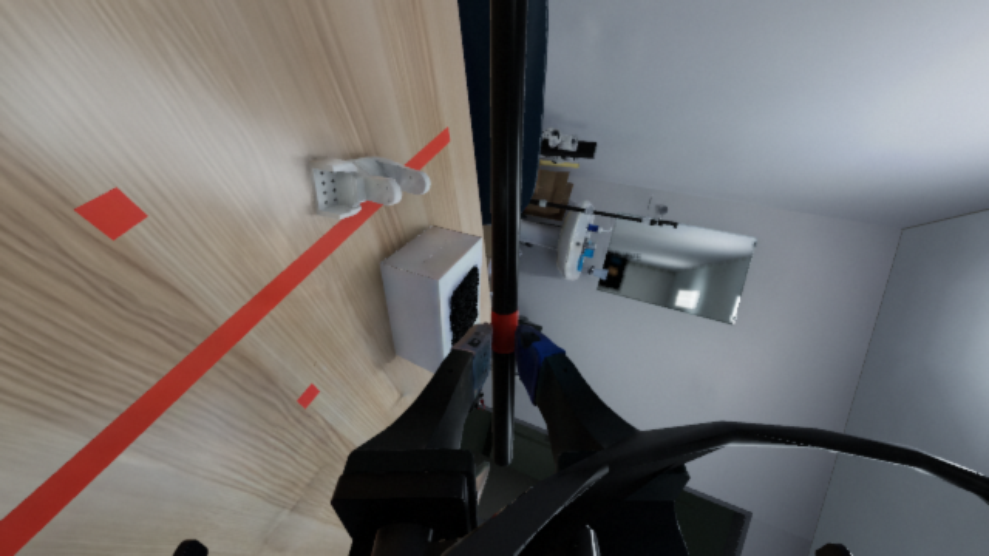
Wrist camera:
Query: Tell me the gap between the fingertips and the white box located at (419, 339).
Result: About 11.0 inches.
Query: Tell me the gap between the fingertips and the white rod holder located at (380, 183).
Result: About 7.2 inches.
